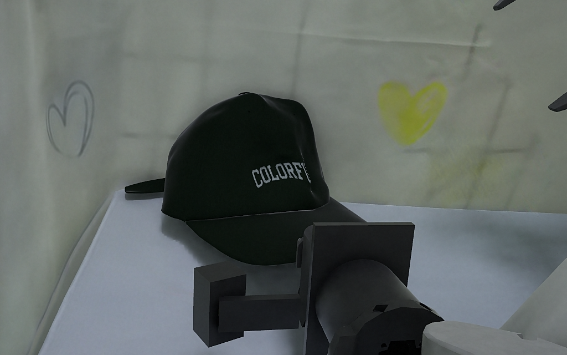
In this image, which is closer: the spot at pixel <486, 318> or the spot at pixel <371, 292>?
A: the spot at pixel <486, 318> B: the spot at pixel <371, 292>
B
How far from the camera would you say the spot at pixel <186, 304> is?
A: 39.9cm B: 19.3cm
A
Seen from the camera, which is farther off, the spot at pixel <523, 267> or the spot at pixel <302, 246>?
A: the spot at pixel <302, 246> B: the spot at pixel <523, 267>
B
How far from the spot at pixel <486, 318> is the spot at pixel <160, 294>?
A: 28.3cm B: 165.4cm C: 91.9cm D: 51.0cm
A
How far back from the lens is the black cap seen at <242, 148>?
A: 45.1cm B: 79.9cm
A
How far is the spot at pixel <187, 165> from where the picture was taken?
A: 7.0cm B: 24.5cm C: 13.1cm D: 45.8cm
D
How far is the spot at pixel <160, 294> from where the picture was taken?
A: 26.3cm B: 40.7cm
B
